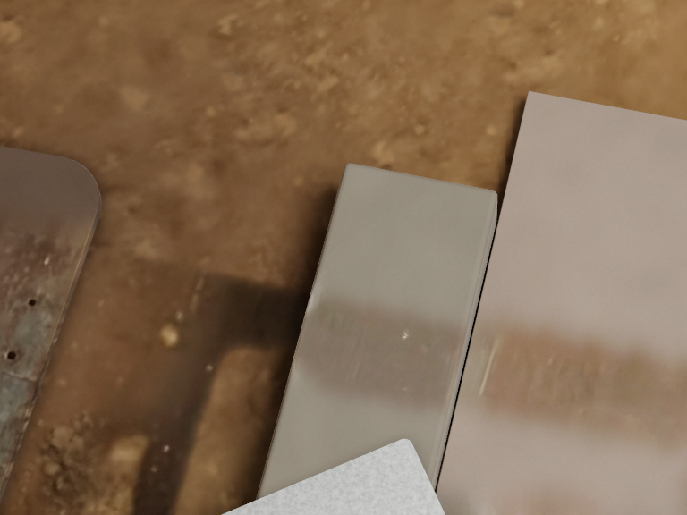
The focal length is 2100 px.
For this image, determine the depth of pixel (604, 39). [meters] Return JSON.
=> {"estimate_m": 1.63}
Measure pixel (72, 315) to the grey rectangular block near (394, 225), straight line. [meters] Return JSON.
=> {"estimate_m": 0.25}
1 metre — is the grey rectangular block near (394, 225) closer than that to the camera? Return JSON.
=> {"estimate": false}
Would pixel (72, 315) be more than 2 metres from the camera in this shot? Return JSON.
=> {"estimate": false}
